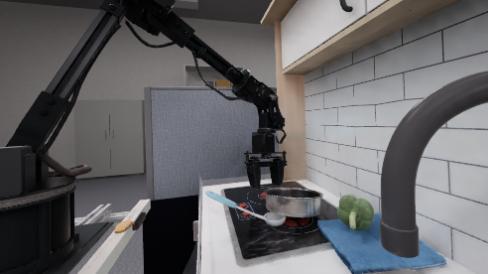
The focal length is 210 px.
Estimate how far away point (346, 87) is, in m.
0.40
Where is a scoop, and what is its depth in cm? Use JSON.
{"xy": [275, 221], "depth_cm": 30.0}
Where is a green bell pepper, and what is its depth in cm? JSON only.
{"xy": [360, 209], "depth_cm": 27.5}
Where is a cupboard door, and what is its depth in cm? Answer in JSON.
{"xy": [347, 5], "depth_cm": 29.7}
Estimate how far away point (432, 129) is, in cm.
13.4
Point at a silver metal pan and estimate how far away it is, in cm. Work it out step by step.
Pixel: (291, 205)
Opposite edges: (265, 200), (320, 203)
Apparent size = √((320 - 265)² + (203 - 200)²) = 55 px
Physical size ≈ 8.4 cm
Distance = focal length · physical size / apparent size = 210 · 8.4 / 55 = 32.1 cm
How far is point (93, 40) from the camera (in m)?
0.28
